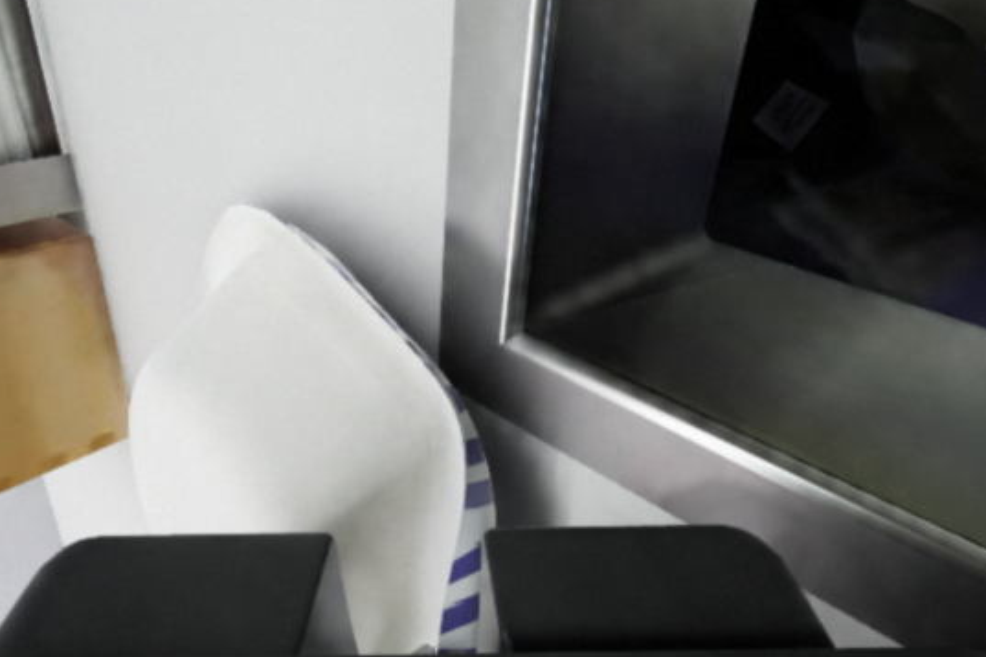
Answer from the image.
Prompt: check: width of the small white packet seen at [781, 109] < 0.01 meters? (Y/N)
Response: N

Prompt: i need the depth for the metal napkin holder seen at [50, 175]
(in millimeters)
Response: 257 millimeters

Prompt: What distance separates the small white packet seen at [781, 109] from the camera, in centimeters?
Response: 37.6 centimeters

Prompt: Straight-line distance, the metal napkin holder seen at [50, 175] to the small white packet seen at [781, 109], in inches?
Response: 13.3 inches

